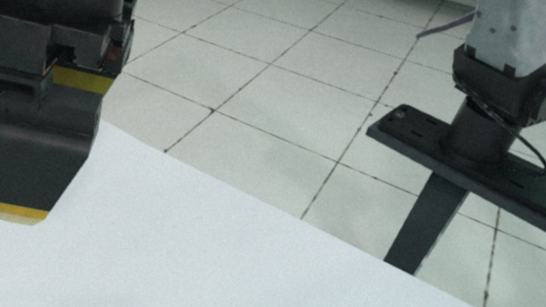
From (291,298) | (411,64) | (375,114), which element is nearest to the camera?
(291,298)

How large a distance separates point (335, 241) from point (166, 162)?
0.19 meters

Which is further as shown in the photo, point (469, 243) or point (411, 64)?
point (411, 64)

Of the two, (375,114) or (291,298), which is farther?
(375,114)

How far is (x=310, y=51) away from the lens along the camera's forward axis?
150.5 centimetres

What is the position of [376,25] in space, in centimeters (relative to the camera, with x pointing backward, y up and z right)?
(-176.8, 47.9, 37.3)

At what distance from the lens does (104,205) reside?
40.3 cm

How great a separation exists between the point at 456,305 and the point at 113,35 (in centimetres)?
35.9

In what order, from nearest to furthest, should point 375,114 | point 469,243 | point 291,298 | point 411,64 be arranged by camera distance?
point 291,298, point 469,243, point 375,114, point 411,64

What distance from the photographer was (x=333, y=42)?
5.210ft

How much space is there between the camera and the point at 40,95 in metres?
0.14

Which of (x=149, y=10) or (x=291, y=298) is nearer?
(x=291, y=298)

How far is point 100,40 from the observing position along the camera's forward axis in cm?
14.6

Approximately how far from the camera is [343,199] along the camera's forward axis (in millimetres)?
963

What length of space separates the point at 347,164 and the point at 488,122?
566 mm

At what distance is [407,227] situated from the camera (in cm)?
62.6

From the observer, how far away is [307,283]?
38.5 centimetres

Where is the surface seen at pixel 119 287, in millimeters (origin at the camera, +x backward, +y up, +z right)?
(-340, -108, -123)

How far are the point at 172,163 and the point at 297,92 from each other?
2.790 feet

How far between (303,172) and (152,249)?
0.66 m

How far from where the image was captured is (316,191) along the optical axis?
968mm

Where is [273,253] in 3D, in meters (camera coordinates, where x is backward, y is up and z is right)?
(-0.402, -0.090, -0.001)

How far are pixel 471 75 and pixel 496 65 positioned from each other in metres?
0.03
